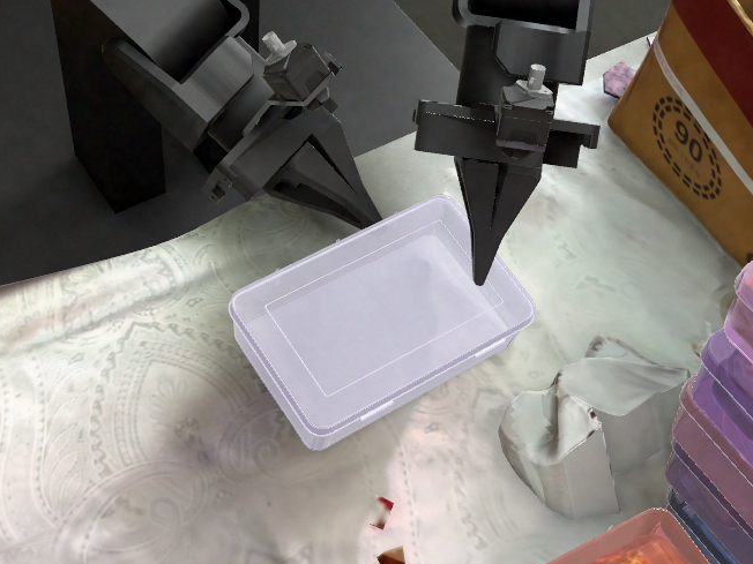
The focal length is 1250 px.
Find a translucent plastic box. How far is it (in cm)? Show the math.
Location: (314, 352)
Endpoints: (339, 238), (424, 393)
Span in the image = sqrt((424 - 339)^2 + (393 - 238)^2) = 177 px
Actual span: about 10.4 cm
Distance from the camera = focal length * actual span / span in the image = 1250 * 10.4 / 177 = 73.4 cm
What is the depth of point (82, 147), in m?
1.10
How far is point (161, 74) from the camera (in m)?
0.73
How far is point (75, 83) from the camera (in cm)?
102.9
